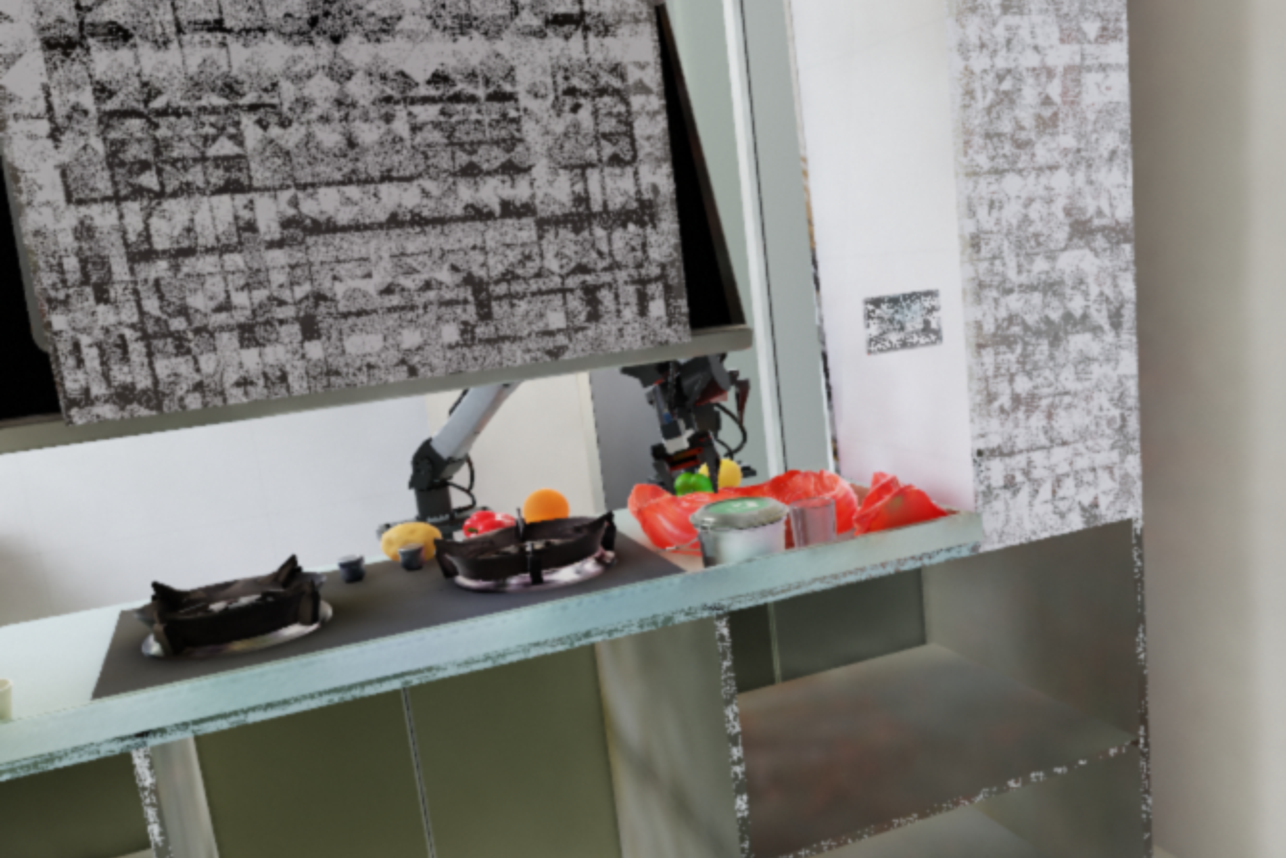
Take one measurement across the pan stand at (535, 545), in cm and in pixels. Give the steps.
True span ≈ 26.0 cm
Edges: (434, 542), (613, 549)
Apparent span = √((613 − 434)² + (549 − 542)²) = 179 px
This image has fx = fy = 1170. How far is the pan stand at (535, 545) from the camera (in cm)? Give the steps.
Distance from the camera = focal length × true span / apparent span = 1170 × 26.0 / 179 = 169.9 cm
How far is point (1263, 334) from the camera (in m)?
1.845
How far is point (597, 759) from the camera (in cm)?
217.1
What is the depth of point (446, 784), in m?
2.060
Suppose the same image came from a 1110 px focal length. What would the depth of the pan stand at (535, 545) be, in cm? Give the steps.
Distance from the camera = focal length × true span / apparent span = 1110 × 26.0 / 179 = 161.2 cm
